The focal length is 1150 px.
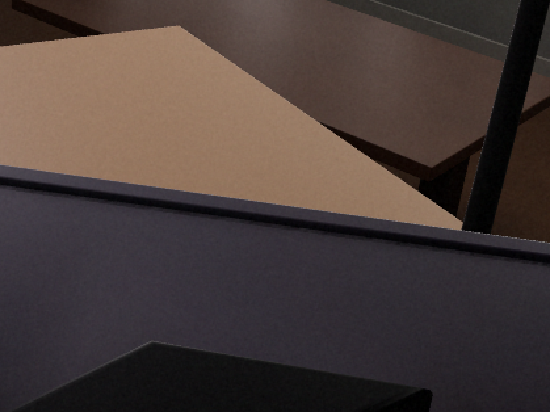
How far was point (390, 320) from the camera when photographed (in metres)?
0.519

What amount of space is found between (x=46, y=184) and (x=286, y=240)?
12.7cm

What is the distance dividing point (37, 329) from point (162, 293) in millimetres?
62

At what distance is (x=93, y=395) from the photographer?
401 mm

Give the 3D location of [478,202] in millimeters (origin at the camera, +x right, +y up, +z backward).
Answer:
(124, 2, -706)

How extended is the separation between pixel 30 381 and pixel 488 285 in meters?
0.228

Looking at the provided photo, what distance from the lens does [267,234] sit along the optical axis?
577mm

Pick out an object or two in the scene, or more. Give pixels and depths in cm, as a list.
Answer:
- flat black box (172, 400): 40.4 cm

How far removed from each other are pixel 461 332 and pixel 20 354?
0.194 metres

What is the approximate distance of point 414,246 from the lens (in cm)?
58.3

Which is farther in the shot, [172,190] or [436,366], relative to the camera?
[172,190]

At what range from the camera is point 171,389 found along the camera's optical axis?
40.9cm

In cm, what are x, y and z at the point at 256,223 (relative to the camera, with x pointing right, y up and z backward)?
(-0.9, -0.9, -58.5)

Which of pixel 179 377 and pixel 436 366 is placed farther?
pixel 436 366

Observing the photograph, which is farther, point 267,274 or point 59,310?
point 267,274

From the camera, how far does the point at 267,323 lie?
0.506m

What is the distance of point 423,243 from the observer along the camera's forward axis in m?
0.584

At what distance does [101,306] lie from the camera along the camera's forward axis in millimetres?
503
